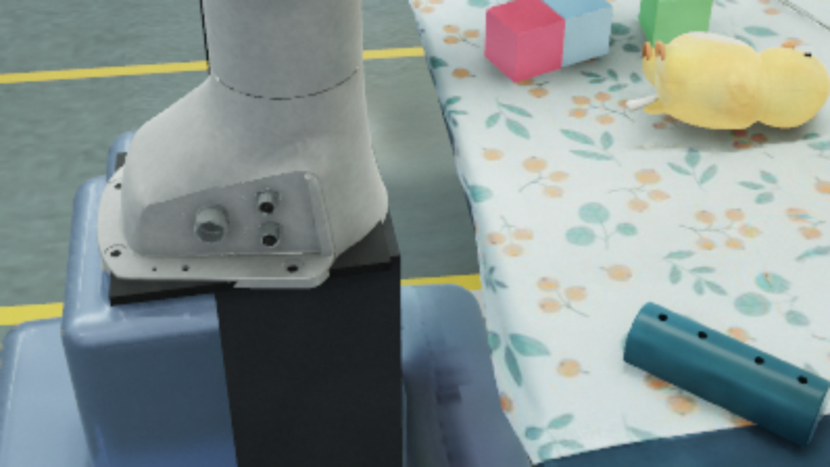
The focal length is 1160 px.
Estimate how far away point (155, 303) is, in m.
1.16
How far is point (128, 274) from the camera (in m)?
0.84
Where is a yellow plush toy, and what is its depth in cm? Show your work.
Location: (708, 69)
Opposite edges: (644, 74), (829, 91)
Size in the image = sqrt((829 - 644)^2 + (91 - 74)^2) = 186 px
True size: about 20.6 cm
Depth = focal length * true size / size in the image = 1160 * 20.6 / 186 = 128.5 cm
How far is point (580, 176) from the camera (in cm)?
126.8
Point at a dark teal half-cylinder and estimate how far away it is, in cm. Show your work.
Location: (672, 340)
Opposite edges: (630, 330), (823, 416)
Size in the image = sqrt((823 - 630)^2 + (416 - 330)^2) = 211 px
True size: about 17.2 cm
Depth = focal length * true size / size in the image = 1160 * 17.2 / 211 = 94.6 cm
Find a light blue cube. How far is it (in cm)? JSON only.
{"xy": [587, 13], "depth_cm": 142.2}
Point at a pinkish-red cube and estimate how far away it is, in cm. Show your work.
Location: (539, 51)
Opposite edges: (486, 39), (562, 39)
Size in the image = 562 - 486 = 76 px
True size: about 9.5 cm
Depth = focal length * true size / size in the image = 1160 * 9.5 / 76 = 145.0 cm
